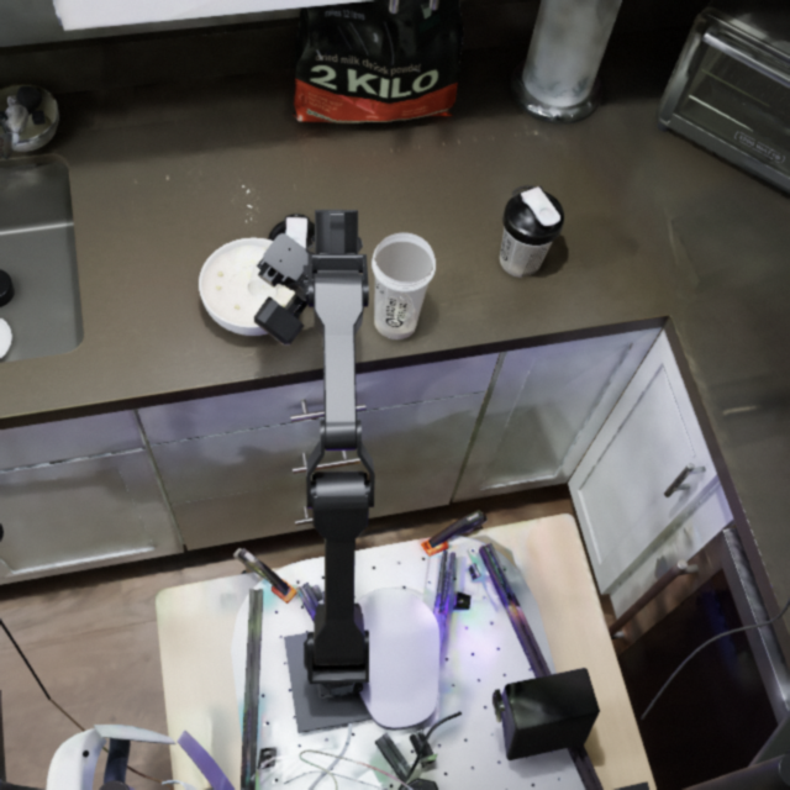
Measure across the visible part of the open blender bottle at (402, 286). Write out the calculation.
Real size ≈ 8.0 cm
Edges: (375, 286), (428, 286)
Size in the image = 428 - 375 = 53 px
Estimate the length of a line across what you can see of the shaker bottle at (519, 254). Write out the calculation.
Real size ≈ 7.0 cm
Edges: (501, 248), (541, 262)
Size in the image = √((541 - 501)² + (262 - 248)²) = 42 px
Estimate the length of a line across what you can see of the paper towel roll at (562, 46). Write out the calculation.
Real size ≈ 12.5 cm
Edges: (532, 38), (602, 57)
Size in the image = √((602 - 532)² + (57 - 38)²) = 73 px
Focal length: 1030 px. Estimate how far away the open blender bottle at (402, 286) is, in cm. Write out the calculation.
Depth = focal length × real size / size in the image = 1030 × 8.0 / 53 = 155.5 cm
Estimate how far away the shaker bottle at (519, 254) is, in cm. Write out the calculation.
Depth = focal length × real size / size in the image = 1030 × 7.0 / 42 = 171.7 cm
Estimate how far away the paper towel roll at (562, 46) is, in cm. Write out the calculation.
Depth = focal length × real size / size in the image = 1030 × 12.5 / 73 = 176.4 cm
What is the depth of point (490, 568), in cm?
160.7
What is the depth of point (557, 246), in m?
1.762
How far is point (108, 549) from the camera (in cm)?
220.7
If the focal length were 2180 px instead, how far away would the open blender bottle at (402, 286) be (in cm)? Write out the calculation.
Depth = focal length × real size / size in the image = 2180 × 8.0 / 53 = 329.1 cm
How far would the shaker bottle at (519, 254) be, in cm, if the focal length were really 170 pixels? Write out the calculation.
Depth = focal length × real size / size in the image = 170 × 7.0 / 42 = 28.3 cm
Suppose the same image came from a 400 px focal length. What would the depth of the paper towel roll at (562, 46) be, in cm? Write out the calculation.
Depth = focal length × real size / size in the image = 400 × 12.5 / 73 = 68.5 cm
